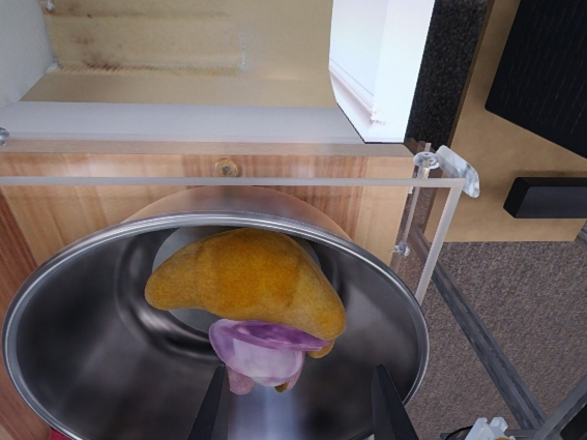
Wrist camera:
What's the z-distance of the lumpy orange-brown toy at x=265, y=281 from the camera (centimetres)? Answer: 10.0 cm
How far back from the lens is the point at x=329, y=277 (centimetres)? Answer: 13.6 cm
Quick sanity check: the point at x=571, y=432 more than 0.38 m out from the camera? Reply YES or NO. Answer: NO
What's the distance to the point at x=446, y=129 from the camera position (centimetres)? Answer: 66.1 cm
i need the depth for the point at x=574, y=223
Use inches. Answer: 23.2 in
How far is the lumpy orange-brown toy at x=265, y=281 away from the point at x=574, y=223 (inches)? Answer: 27.5 in
